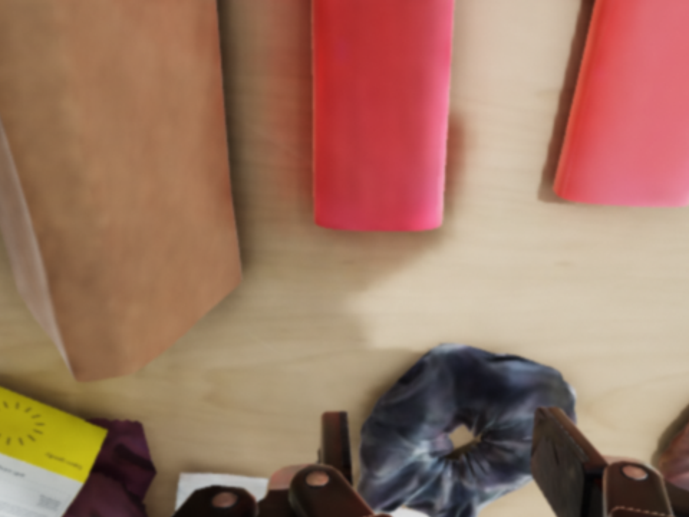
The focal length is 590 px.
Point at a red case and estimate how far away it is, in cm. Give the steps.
Location: (399, 81)
Edge pixels: (312, 113), (447, 113)
Size in the image = 447 - 312 = 135 px
True size ~ 3.8 cm
Depth = focal length * true size / size in the image = 590 * 3.8 / 135 = 16.6 cm
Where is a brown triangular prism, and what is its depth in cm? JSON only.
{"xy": [99, 177], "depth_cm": 14.0}
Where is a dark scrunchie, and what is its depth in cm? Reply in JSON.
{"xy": [395, 443], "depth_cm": 24.5}
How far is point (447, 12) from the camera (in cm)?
15.5
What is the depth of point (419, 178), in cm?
17.6
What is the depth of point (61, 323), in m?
0.15
